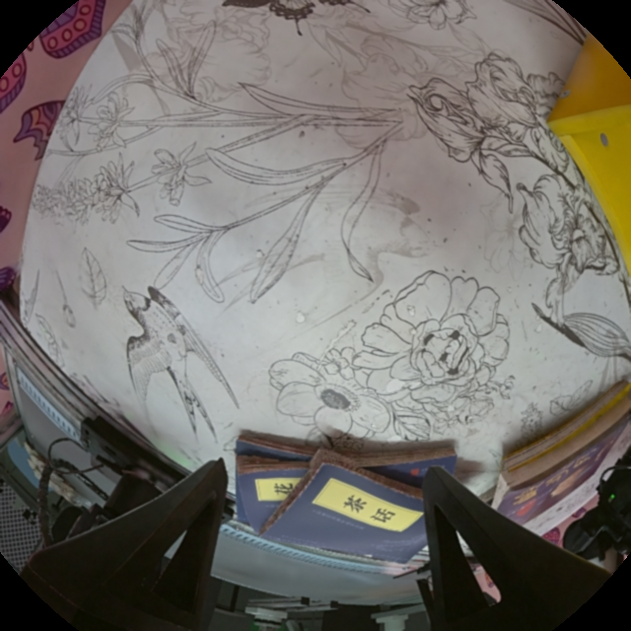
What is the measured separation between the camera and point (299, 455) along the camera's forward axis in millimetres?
192

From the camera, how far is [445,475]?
2.96 inches

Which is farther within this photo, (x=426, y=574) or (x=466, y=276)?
(x=426, y=574)

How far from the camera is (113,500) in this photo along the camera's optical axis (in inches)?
6.72

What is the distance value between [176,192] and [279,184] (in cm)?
6.3

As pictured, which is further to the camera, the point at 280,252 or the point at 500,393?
the point at 500,393

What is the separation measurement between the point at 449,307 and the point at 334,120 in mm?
126

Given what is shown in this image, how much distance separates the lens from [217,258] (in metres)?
0.150

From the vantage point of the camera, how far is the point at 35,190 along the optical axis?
0.131m

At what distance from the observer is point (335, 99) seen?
11.2cm

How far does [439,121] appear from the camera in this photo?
11.2cm

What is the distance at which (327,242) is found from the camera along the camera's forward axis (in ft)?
0.470

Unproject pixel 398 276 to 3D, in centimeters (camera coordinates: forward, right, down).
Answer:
(14.8, 4.7, -2.2)

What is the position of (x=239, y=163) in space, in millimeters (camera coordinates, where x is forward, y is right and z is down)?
(129, -42, -83)

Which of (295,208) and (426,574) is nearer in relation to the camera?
(295,208)

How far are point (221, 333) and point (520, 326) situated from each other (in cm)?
20.6

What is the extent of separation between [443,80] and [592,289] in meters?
0.191
